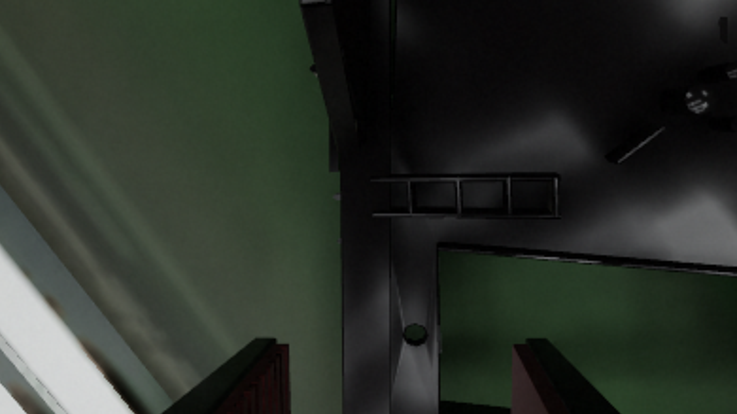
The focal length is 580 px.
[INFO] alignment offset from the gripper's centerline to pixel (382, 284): Left 0.004 m; up 0.021 m.
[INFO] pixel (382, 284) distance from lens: 0.129 m.
